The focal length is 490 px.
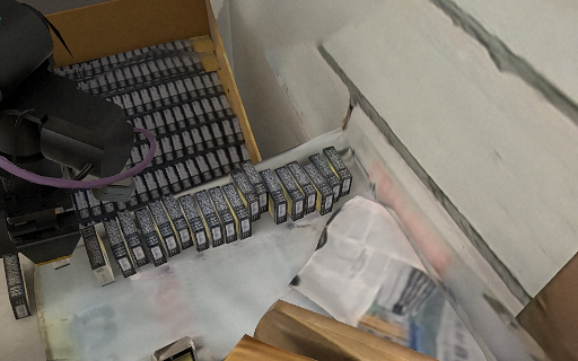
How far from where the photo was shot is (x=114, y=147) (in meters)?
0.43

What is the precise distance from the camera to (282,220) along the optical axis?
2.344ft

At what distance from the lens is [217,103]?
99.4cm

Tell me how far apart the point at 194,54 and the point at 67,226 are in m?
0.75

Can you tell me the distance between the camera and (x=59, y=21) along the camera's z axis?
105.2 cm

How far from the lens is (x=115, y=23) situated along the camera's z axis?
1.10 metres

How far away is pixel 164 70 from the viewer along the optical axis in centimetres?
112.4

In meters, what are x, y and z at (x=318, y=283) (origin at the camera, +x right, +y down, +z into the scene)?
(0.039, 0.135, 0.639)

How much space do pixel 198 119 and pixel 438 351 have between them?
62.1 centimetres

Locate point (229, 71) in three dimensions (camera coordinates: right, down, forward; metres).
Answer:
(-0.114, -0.210, 0.941)

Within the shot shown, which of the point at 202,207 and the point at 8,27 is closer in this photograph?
the point at 8,27

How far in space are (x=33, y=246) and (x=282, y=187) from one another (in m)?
0.34

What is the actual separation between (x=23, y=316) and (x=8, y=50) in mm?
383

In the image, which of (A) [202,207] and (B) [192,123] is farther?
(B) [192,123]

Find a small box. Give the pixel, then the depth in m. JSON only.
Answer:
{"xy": [303, 185], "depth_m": 0.701}

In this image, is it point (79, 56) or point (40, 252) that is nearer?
point (40, 252)

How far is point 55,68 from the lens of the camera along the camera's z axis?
1.11 metres

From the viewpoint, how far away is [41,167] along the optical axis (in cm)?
46.8
